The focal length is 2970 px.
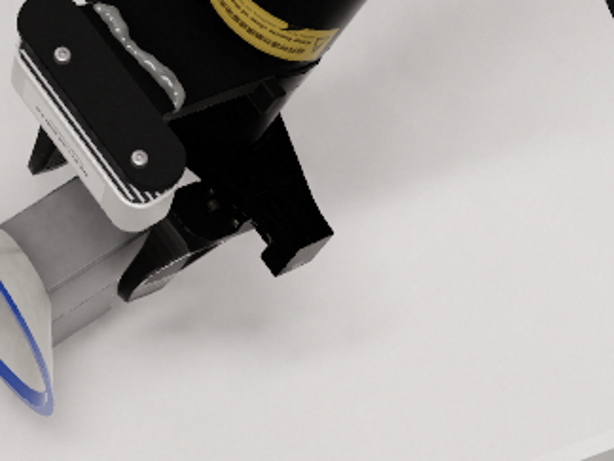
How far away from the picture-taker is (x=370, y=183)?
1.211 m

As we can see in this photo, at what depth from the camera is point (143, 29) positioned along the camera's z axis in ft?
3.334

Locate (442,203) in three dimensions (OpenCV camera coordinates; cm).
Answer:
(5.5, -1.1, 121.1)

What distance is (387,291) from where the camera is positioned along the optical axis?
119.5cm

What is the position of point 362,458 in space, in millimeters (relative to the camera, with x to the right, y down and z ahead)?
(22, 89, 1168)

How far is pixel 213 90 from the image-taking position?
101.3cm

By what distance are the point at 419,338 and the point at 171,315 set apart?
0.099 metres

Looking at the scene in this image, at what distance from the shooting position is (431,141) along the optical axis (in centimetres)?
122.1

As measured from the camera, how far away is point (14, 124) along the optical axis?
1.206 meters

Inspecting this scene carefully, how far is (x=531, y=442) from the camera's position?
117.7 cm

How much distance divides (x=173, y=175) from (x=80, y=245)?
13.7 centimetres

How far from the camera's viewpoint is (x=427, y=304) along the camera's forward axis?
1.194 meters

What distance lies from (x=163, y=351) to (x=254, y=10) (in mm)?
210
